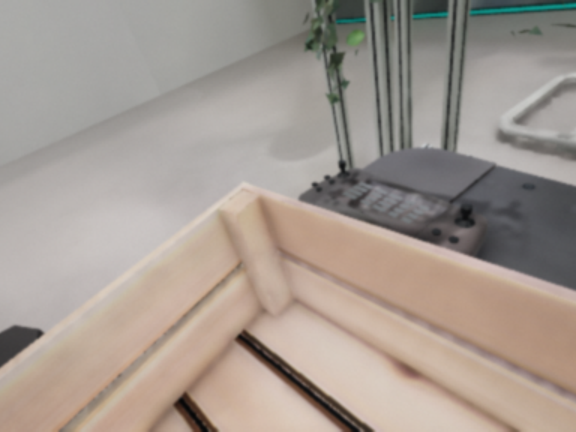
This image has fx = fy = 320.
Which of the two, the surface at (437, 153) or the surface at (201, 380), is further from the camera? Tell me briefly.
The surface at (437, 153) is the farther one.

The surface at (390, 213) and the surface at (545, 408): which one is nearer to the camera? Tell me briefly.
the surface at (545, 408)

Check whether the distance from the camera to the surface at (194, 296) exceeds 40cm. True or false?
false

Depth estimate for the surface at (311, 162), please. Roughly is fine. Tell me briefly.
It's about 148cm away.

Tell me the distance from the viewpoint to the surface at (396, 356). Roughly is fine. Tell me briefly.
26cm or so.

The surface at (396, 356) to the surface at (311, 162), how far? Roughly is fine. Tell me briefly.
Just about 127cm.

